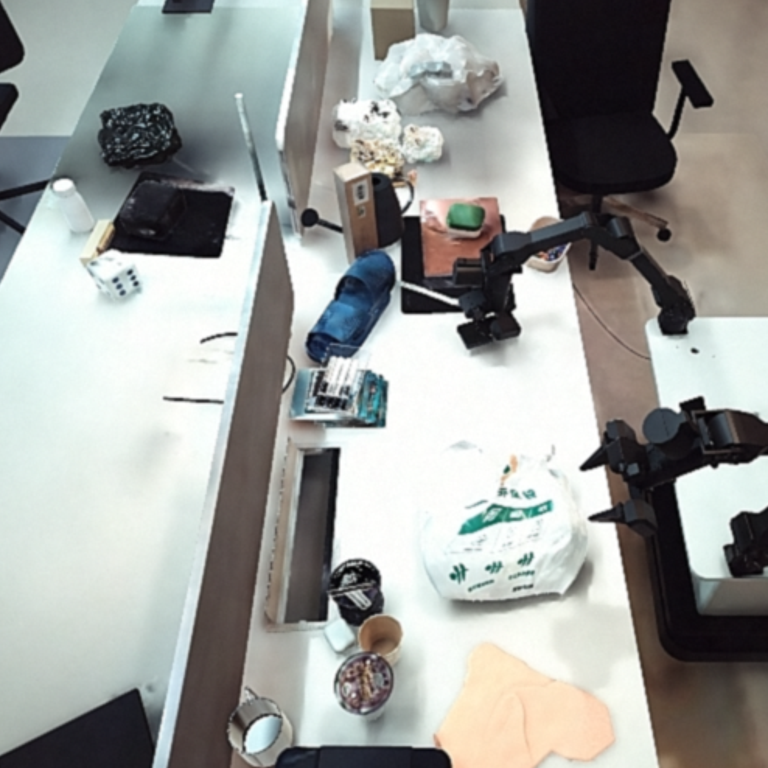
> Between the towel near (x=498, y=757) and the white bag near (x=468, y=81), which is further from where the shot was taken?
white bag
> Checking: how far is the brown paper cup near (x=383, y=631) from my camera right now, in m? A rough figure will do. Digits only.
1.3
> Please check if the white plastic bag near (x=485, y=526)'s width goes beyond 0.4m. Yes or no?
no
